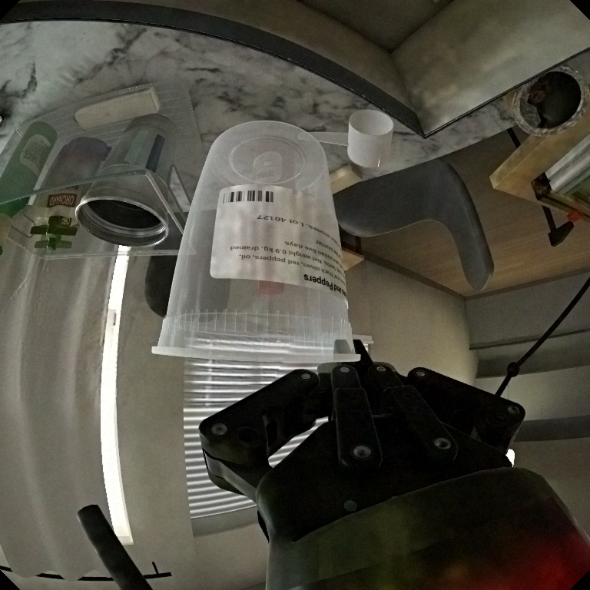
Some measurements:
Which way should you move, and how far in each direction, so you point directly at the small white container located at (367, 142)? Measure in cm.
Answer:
right: 3.8cm, up: 16.3cm
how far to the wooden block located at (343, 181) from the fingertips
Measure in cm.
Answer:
25.5cm
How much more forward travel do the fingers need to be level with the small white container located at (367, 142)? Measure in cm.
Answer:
10.7cm
